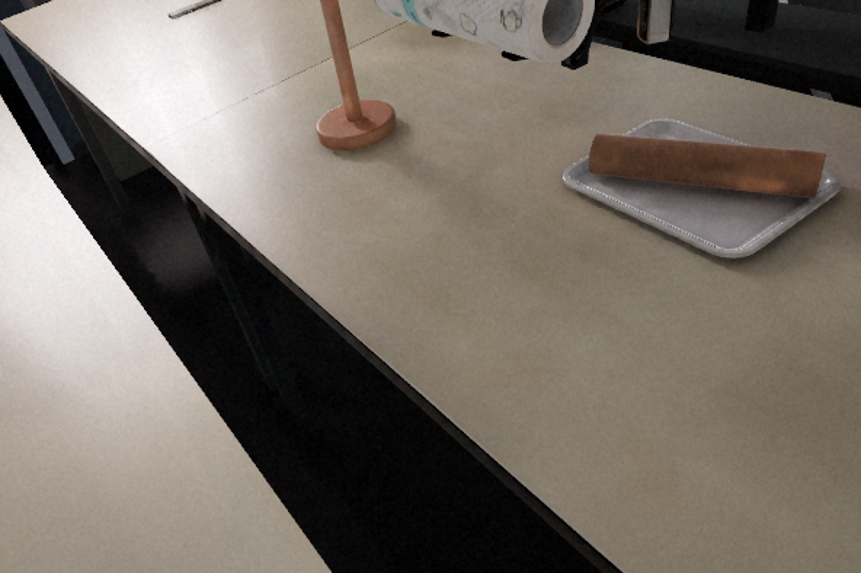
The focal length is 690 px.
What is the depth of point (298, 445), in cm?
161.8
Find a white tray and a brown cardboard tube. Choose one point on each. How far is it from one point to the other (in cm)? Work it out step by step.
White tray: pixel (761, 215), depth ≈ 75.9 cm
Brown cardboard tube: pixel (684, 169), depth ≈ 79.7 cm
Difference across the image ≈ 9.1 cm
Depth difference = 79.7 - 75.9 = 3.8 cm
Distance = sqrt(difference across the image^2 + depth difference^2) = sqrt(9.1^2 + 3.8^2) = 9.9 cm
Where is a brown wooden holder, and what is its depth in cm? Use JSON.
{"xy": [355, 121], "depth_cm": 108.0}
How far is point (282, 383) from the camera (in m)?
1.616
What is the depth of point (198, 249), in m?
2.330
